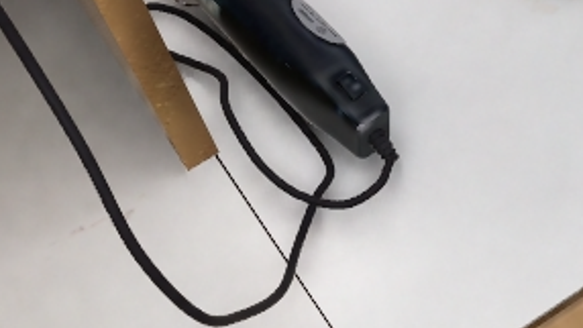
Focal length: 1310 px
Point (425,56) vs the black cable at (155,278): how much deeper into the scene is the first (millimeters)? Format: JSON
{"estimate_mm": 223}
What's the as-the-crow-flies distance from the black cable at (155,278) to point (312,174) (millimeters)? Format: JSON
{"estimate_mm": 212}
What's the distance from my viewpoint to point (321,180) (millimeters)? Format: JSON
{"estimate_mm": 706}
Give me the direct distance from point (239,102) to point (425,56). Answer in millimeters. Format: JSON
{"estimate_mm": 108}
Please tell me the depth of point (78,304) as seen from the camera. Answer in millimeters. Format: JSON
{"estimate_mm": 698}
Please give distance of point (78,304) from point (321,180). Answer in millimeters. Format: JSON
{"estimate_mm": 141}
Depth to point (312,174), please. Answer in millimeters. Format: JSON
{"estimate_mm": 709}
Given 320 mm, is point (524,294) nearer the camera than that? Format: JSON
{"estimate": false}
